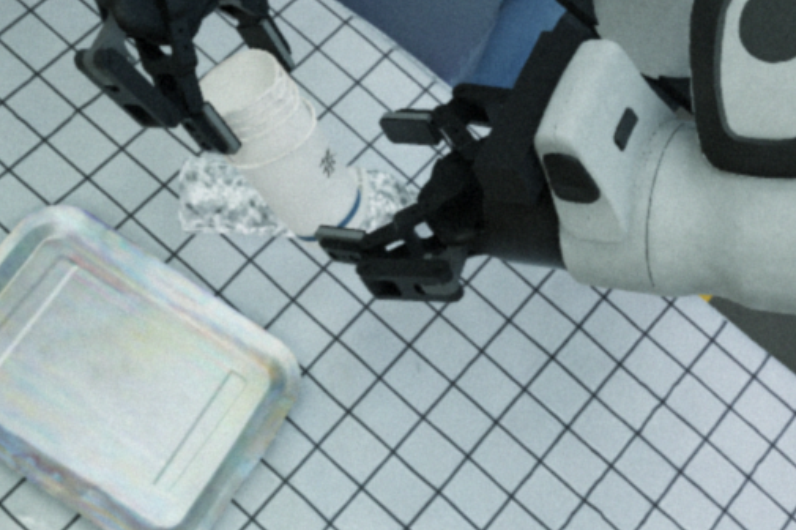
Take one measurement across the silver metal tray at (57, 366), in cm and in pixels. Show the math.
Physical size ≈ 19.2 cm
Opposite edges: (33, 482), (175, 269)
Apparent size = sqrt((175 - 33)^2 + (482 - 269)^2) = 256 px
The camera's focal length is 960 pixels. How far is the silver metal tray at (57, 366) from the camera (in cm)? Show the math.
Depth = focal length * physical size / apparent size = 960 * 19.2 / 256 = 72.0 cm
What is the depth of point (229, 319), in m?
0.746
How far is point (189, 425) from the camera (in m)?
0.725
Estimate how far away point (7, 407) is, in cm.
70.5
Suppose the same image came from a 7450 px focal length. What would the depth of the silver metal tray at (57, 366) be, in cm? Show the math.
Depth = focal length * physical size / apparent size = 7450 * 19.2 / 256 = 558.8 cm
